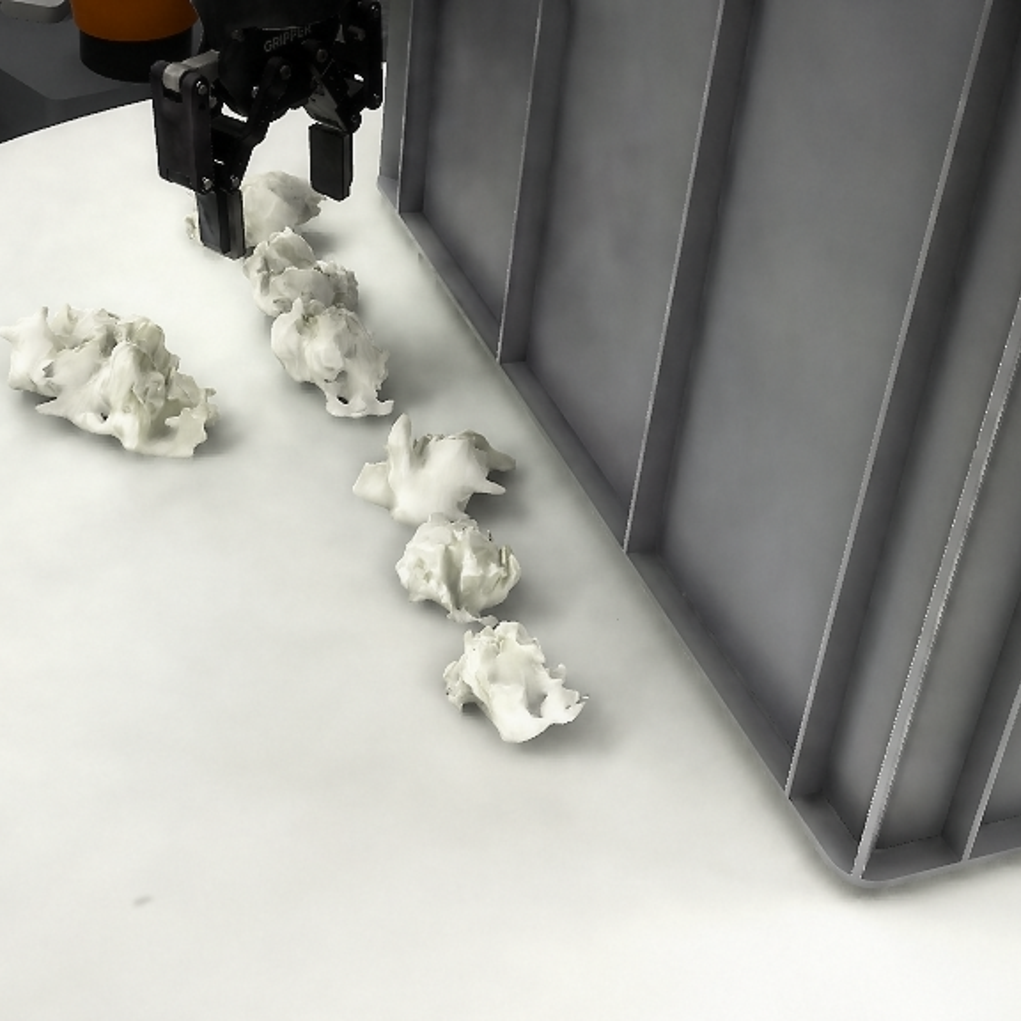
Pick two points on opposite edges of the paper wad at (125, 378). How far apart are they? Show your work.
True size ≈ 10.5 cm
Edges: (3, 326), (217, 418)
Size in the image = √((217 − 3)² + (418 − 326)²) = 233 px
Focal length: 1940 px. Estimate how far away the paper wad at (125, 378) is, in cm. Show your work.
Distance from the camera = focal length × true size ÷ size in the image = 1940 × 10.5 ÷ 233 = 87.4 cm
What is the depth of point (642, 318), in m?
0.86
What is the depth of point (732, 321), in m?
0.79
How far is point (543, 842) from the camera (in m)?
0.74
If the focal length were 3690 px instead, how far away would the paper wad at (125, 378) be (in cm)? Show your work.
Distance from the camera = focal length × true size ÷ size in the image = 3690 × 10.5 ÷ 233 = 166.3 cm
